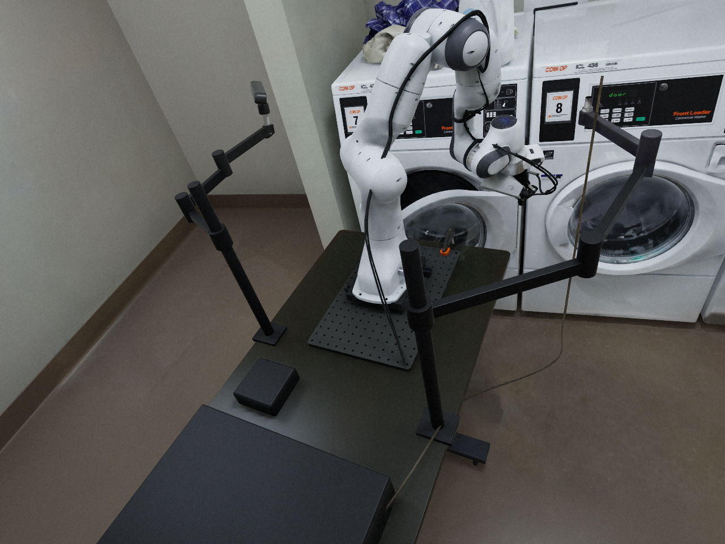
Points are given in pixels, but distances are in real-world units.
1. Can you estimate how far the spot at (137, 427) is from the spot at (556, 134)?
2.1 meters
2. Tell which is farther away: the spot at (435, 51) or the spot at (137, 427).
The spot at (137, 427)
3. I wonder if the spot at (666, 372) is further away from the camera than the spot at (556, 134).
Yes
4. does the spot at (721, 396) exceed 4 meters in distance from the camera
No
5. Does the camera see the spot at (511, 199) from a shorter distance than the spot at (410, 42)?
No
